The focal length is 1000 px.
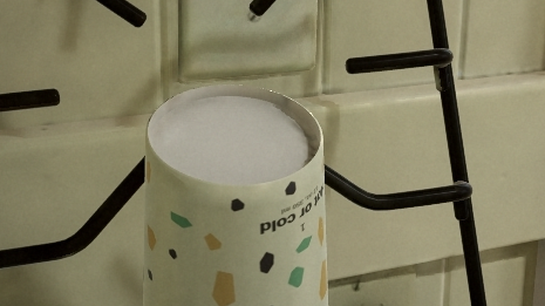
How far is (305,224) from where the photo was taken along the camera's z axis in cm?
33.9

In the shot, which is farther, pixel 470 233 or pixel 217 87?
pixel 470 233

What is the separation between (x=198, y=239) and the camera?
332mm

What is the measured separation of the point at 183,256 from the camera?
1.111 ft

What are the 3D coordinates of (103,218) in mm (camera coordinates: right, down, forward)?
(-64, 25, 386)

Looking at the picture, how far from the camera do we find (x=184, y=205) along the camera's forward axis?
32.7cm

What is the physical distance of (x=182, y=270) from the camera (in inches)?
13.47

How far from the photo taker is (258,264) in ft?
1.100

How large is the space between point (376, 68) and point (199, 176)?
0.114m

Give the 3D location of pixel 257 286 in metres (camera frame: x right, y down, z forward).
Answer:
(-0.005, 0.045, 0.340)

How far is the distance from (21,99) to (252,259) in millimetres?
114

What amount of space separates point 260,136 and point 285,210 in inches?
1.31

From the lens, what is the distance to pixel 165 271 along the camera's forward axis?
34.9 centimetres

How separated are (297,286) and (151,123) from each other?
76 millimetres

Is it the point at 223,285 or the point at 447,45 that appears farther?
the point at 447,45

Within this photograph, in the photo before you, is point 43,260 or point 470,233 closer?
point 43,260

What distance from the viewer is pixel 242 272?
33.6 cm
